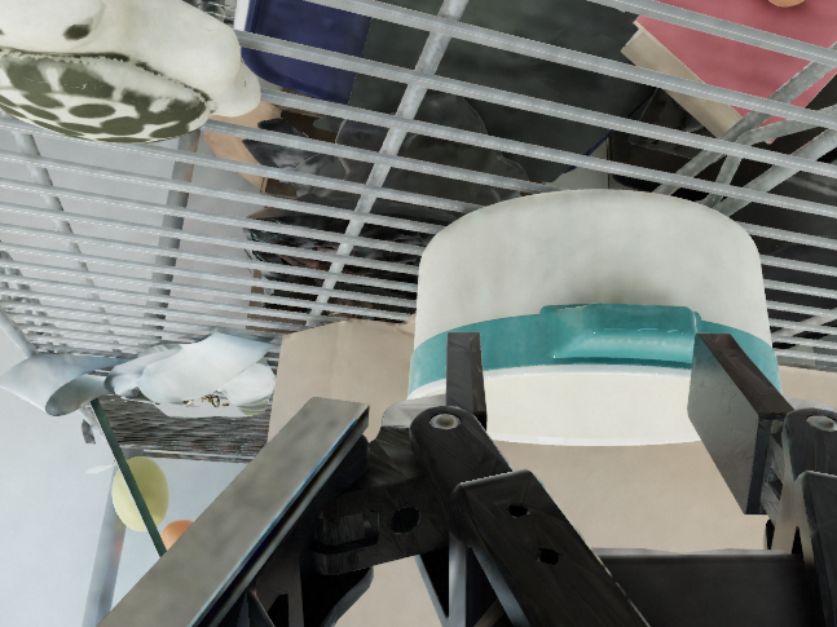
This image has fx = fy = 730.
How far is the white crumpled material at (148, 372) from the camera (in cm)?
41.4
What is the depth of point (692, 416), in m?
0.17
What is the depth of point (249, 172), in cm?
22.0
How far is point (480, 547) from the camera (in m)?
0.09
